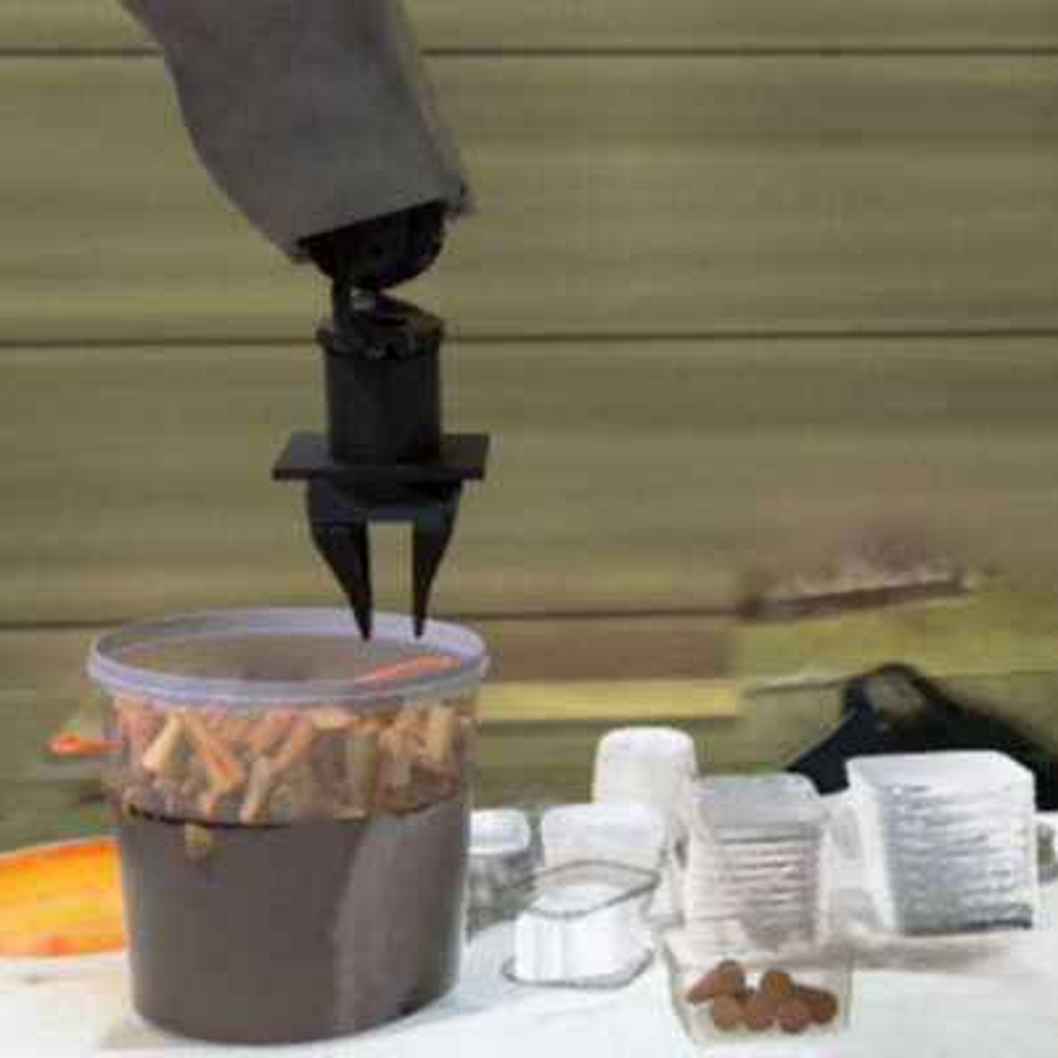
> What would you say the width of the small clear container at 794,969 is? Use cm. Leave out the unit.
9.2
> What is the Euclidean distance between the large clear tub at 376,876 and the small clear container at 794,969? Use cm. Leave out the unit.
20.6
